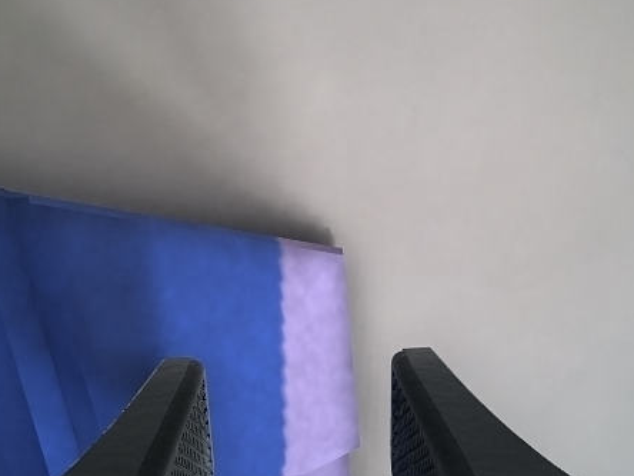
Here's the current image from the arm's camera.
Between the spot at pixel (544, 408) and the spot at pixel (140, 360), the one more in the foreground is the spot at pixel (140, 360).
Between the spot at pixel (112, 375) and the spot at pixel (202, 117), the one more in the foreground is the spot at pixel (112, 375).
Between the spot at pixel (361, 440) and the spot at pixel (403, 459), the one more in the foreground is the spot at pixel (403, 459).
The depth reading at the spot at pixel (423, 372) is 0.111 meters.
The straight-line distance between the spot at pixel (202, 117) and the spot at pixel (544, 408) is 0.086 meters.
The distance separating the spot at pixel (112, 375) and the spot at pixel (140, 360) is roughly 0.005 meters.
